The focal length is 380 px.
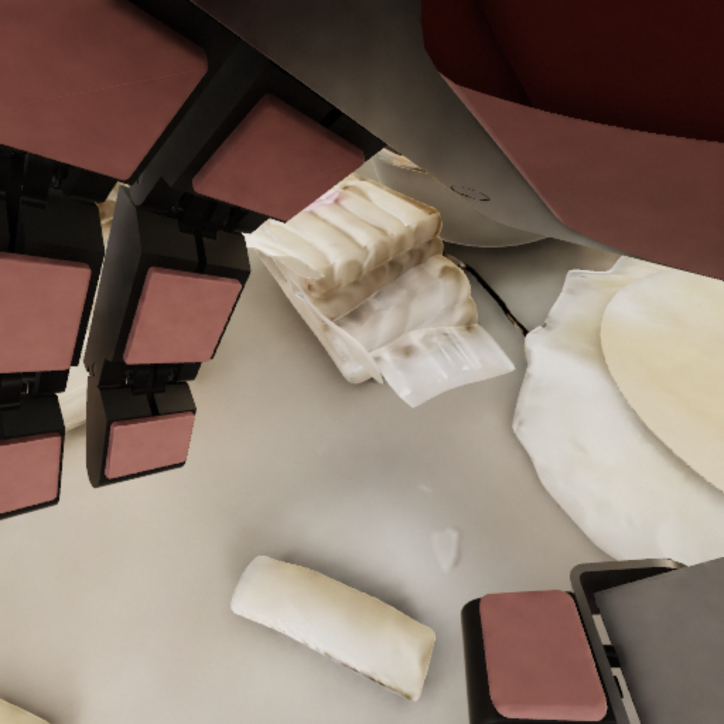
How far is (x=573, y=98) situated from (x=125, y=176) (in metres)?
0.071

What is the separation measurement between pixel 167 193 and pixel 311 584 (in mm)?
141

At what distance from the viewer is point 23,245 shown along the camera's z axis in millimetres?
71

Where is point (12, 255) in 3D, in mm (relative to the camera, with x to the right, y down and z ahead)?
(-65, -20, 70)

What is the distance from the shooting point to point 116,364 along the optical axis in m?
0.105

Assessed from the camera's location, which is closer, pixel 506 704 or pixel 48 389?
pixel 506 704

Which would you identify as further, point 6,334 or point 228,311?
point 228,311

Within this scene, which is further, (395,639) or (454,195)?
(454,195)

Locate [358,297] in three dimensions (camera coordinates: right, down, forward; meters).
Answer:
(-0.002, -0.035, 0.207)

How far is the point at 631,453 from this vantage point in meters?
0.168

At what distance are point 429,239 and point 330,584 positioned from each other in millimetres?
180

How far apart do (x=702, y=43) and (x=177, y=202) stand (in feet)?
0.317

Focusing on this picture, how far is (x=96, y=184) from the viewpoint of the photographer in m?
0.074

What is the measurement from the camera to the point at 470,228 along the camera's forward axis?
10.49 inches

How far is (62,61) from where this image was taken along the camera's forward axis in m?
0.044

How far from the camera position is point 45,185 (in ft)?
0.234

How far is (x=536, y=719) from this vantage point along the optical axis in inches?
2.78
